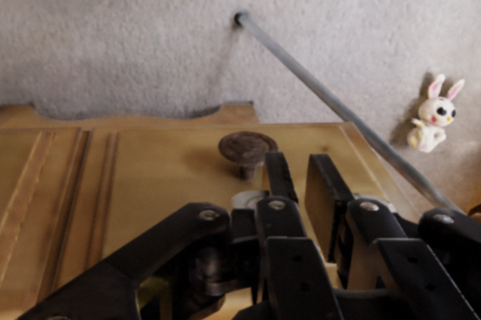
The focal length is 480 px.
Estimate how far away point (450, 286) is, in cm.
9.4
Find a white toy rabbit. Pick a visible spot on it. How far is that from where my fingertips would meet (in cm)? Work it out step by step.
Where the fingertips would meet: at (294, 178), depth ~ 17.5 cm
White toy rabbit: at (430, 123), depth ~ 80.8 cm
Forward = object depth - fingertip depth = 80.8 - 17.5 = 63.3 cm
Right of the fingertips ~ 29.1 cm
Down from the fingertips ~ -4.8 cm
Straight-line distance = sqrt(forward**2 + right**2 + down**2) = sqrt(63.3**2 + 29.1**2 + (-4.8)**2) = 69.8 cm
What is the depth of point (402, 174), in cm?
49.8
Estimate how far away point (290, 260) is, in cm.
9.9
